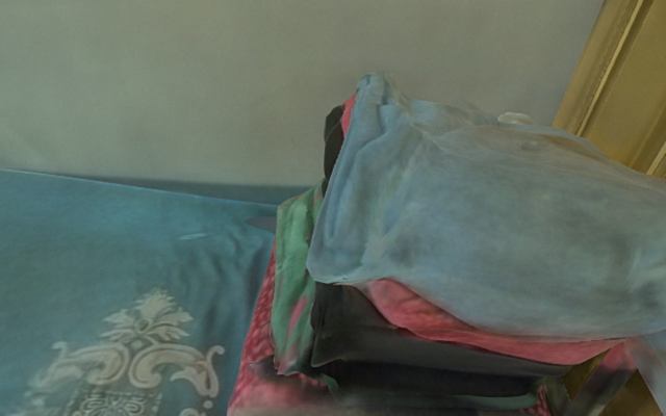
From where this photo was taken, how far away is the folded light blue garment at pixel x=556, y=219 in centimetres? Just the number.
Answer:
28.0
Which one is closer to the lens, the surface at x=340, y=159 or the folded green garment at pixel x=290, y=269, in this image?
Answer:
surface at x=340, y=159
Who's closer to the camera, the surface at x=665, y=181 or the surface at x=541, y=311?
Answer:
surface at x=541, y=311
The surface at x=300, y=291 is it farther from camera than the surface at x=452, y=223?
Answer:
Yes.
